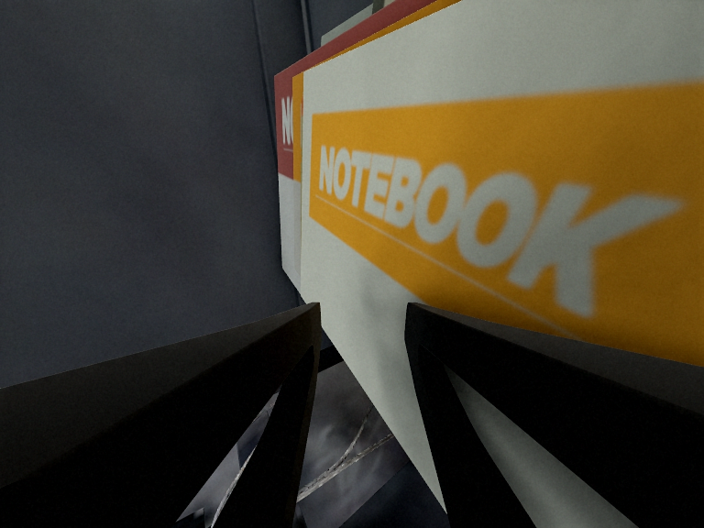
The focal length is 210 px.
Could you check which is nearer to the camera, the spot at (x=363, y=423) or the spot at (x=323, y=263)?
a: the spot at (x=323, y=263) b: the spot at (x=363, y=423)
a: the spot at (x=323, y=263)
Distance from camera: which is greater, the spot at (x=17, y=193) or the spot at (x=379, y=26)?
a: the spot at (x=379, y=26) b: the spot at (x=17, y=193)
b: the spot at (x=17, y=193)
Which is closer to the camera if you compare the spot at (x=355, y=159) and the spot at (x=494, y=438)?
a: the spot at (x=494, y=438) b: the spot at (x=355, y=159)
a: the spot at (x=494, y=438)
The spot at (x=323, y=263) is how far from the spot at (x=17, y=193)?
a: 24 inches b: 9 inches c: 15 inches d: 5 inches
b: 9 inches
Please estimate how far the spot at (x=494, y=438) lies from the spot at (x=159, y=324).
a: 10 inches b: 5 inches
a: 10 inches
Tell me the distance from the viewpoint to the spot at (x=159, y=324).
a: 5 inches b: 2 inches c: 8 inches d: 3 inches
c: 8 inches
